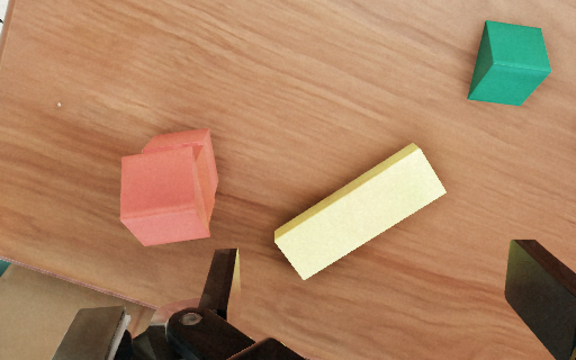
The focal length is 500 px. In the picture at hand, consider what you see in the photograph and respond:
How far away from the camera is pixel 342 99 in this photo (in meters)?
0.260

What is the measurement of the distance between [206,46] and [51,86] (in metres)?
0.081

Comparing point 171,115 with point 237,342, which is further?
point 171,115

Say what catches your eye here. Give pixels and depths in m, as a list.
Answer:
- long yellow block [390,203]: 0.263 m
- green block [503,71]: 0.241 m
- red cube [205,170]: 0.227 m
- red block [163,188]: 0.194 m

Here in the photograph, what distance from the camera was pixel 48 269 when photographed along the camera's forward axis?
28.2 cm

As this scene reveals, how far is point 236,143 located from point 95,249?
0.329 feet

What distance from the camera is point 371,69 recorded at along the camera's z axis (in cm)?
25.6

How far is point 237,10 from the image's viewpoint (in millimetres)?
245

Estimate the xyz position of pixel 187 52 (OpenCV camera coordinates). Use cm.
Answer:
(-5.0, -6.4, 25.0)

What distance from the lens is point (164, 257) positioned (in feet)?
0.929

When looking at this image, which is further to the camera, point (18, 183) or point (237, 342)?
point (18, 183)

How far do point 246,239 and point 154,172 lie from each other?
9.6 cm

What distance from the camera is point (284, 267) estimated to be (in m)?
0.288

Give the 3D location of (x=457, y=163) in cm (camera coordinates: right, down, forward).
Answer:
(9.2, -0.9, 27.3)

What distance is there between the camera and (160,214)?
19.0 cm

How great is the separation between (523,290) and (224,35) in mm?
176

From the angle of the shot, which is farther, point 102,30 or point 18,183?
point 18,183

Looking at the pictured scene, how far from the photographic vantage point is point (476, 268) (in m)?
0.293
